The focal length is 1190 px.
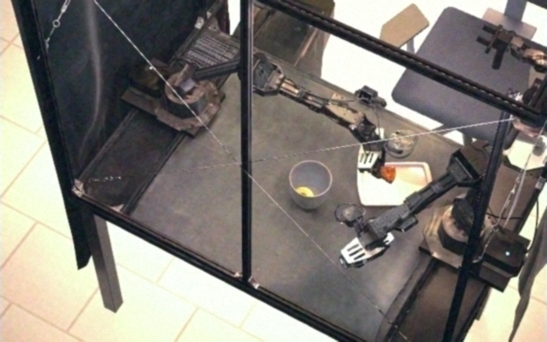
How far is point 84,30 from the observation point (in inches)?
124.77

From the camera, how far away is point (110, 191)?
3.542 metres

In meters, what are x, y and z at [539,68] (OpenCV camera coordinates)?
(0.776, -0.298, 3.454)

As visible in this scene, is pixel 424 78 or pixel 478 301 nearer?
pixel 478 301

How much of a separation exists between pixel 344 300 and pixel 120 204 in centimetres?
72.3

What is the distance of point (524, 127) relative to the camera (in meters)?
3.655

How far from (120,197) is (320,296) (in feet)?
2.194

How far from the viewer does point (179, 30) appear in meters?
3.897

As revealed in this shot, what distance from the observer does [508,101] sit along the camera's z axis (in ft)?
7.081

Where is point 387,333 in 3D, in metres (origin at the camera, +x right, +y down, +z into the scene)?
(0.317, 0.452, 3.289)

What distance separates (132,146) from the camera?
3629 millimetres

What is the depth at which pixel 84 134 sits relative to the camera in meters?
3.488

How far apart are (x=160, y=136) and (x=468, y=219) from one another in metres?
0.987

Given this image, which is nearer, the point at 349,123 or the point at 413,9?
the point at 349,123

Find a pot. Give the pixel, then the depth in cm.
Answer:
(317, 180), 353.8 cm

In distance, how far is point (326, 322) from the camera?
10.860 ft

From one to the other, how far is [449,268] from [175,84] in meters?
0.974

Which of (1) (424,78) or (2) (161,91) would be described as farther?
(1) (424,78)
